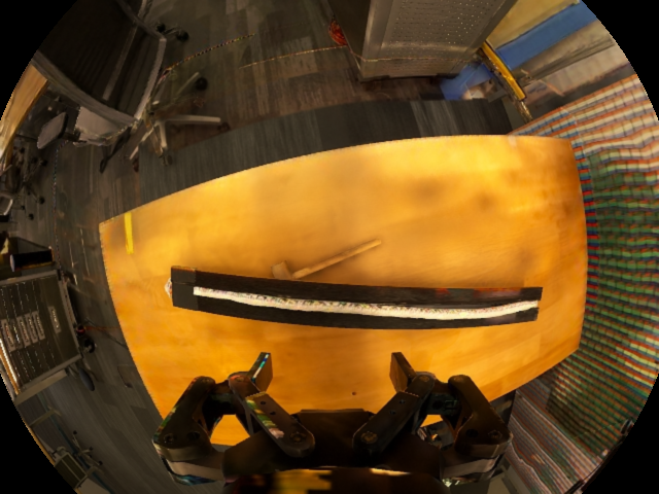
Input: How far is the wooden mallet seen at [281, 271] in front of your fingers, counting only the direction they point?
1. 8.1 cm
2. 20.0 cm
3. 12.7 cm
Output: 2
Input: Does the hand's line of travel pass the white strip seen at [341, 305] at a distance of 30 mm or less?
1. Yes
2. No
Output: 1
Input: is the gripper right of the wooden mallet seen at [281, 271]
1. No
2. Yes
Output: 2
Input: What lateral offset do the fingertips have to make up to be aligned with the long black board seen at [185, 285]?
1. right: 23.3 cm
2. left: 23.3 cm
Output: 2
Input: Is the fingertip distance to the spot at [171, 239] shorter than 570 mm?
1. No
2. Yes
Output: 2
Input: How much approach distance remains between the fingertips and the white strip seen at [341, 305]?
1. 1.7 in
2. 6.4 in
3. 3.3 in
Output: 2
